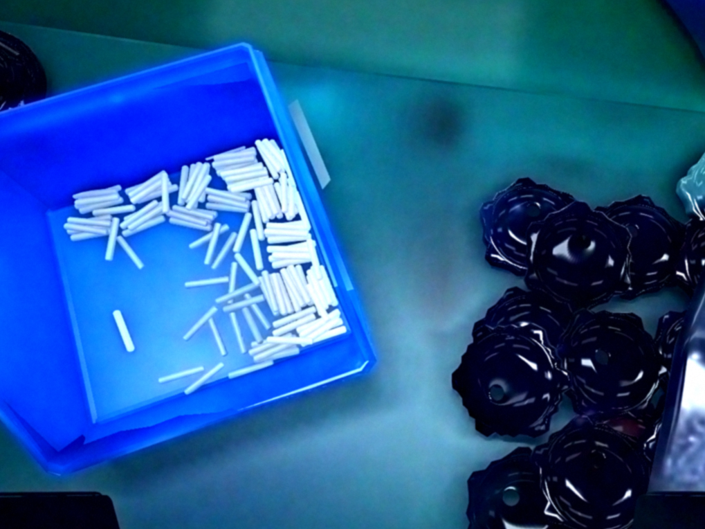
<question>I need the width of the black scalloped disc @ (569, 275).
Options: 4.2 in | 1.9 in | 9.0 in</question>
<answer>1.9 in</answer>
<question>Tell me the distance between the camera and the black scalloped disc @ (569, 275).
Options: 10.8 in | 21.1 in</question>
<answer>10.8 in</answer>
